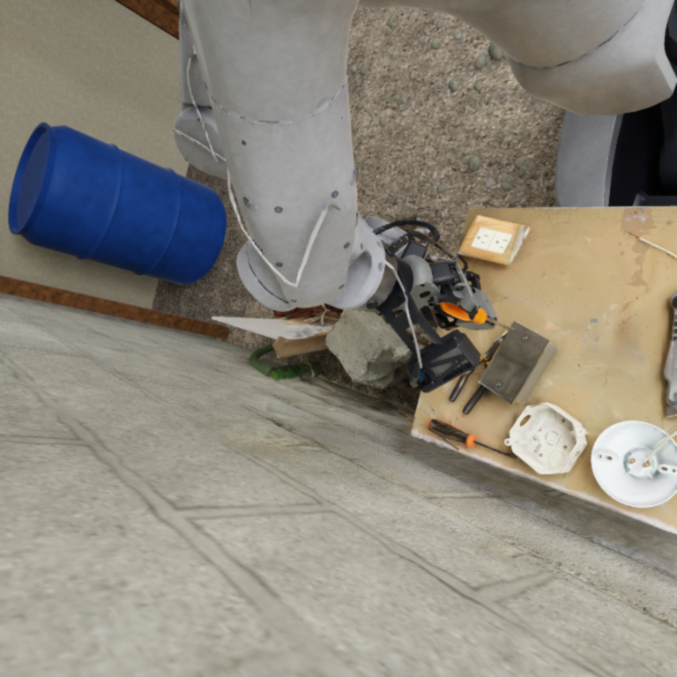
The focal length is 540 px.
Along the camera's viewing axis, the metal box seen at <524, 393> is 0.81 m out.
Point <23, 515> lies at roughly 0.42 m from the camera.
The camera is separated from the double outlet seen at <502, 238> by 0.88 m.
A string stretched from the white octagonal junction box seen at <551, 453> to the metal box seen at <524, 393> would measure 0.09 m.
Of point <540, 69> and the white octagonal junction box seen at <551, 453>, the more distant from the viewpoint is the white octagonal junction box seen at <551, 453>.
